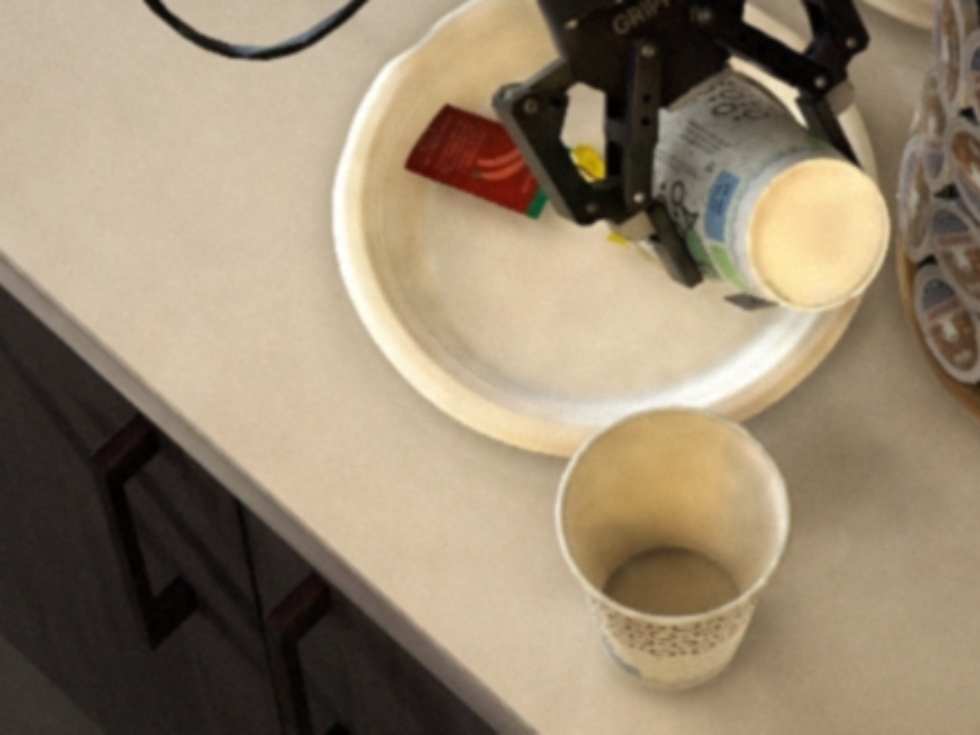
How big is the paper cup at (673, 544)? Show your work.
Real size ≈ 8.6 cm
Edge pixels: (582, 584), (790, 494)
Size in the image = √((790 − 582)² + (584 − 494)²) = 227 px
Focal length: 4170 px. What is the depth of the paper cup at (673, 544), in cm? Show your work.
Distance from the camera = focal length × real size ÷ size in the image = 4170 × 8.6 ÷ 227 = 158.0 cm
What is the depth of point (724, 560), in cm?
165.8
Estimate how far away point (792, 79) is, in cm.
159.8
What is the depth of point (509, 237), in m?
1.74
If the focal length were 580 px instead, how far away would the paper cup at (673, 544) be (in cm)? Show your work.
Distance from the camera = focal length × real size ÷ size in the image = 580 × 8.6 ÷ 227 = 22.0 cm
